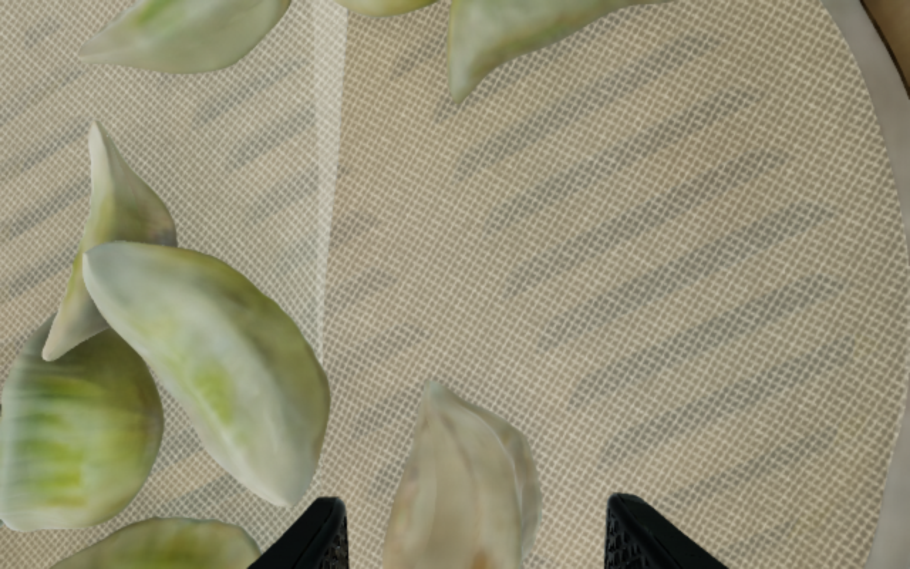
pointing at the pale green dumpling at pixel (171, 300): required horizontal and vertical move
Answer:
left 5.8 cm; up 4.4 cm
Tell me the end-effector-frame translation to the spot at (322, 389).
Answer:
left 3.1 cm; up 2.4 cm; forward 1.6 cm
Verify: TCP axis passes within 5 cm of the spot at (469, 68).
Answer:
no
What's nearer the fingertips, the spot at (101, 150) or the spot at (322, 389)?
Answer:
the spot at (322, 389)
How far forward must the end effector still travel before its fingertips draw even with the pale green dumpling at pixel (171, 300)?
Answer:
1.1 cm
